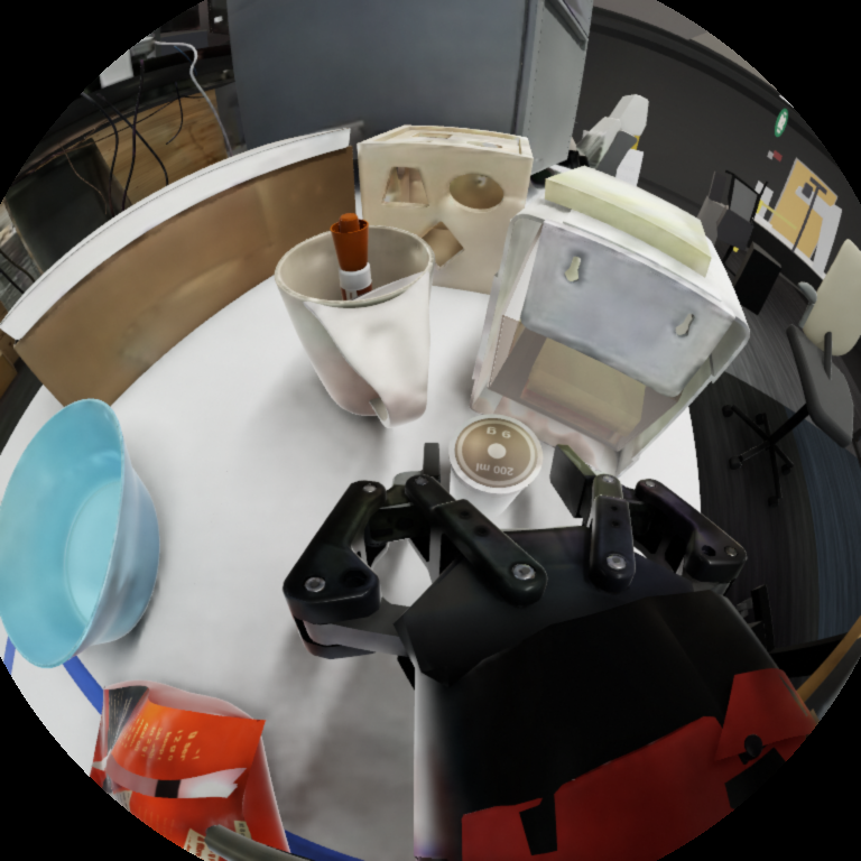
Q1. Aligning with the long cardboard box @ [229, 219]. Lateral correction? Vertical correction (metres)?
A1. 0.225 to the left, 0.181 up

Q2. how far left right up down to get on point [105, 241]
In metres, please.
A2. 0.292 to the left, 0.164 up

Q3. Am I to the right of point [163, 448], meaning I should slide left? Answer yes or no.
A3. Yes

Q4. For alignment with point [224, 392], what lateral step should the arm take (metres)?
A4. 0.197 to the left

Q5. How far above or below the gripper's pointing line does point [224, 392] sit in the in-hand camera (metres)?
A5. 0.021 up

Q6. What forward distance along the tool axis separates the fingertips from the long cardboard box @ [229, 219] (metres)?
A6. 0.134

